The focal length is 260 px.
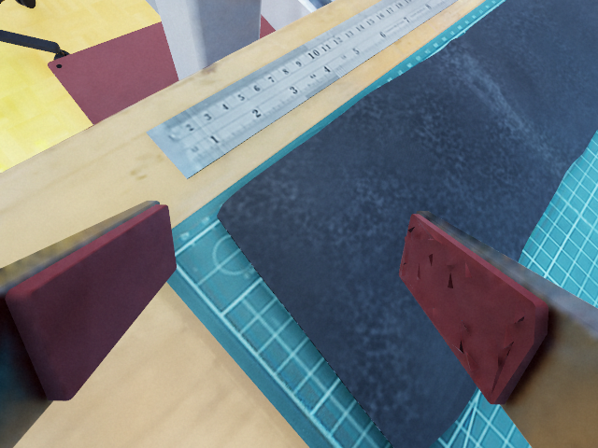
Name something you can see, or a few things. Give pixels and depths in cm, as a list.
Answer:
- silver metal ruler (256, 105): 13.1 cm
- office chair (22, 39): 85.0 cm

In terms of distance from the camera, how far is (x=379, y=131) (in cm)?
13.5

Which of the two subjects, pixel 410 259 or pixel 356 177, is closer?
pixel 410 259

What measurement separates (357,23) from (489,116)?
3.85 inches

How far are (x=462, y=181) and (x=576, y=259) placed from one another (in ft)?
0.262

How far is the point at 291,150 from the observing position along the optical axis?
0.416 ft

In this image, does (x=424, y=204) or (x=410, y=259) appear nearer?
(x=410, y=259)

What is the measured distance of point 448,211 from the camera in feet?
0.428

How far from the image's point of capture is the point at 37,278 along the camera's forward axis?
0.038m

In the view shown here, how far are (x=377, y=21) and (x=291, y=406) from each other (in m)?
0.216

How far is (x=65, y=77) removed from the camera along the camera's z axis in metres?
0.624

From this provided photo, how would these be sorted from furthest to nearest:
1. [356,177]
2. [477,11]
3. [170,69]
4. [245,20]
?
[170,69]
[245,20]
[477,11]
[356,177]

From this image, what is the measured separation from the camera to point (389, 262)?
11.6 cm

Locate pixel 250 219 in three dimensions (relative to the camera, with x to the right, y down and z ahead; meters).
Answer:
(-0.020, -0.002, 0.109)

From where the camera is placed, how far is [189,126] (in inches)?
4.74

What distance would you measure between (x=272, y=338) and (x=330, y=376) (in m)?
0.028

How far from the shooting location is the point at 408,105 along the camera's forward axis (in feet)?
0.473

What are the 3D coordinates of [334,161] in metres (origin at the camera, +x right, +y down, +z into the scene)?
(0.017, -0.030, 0.125)
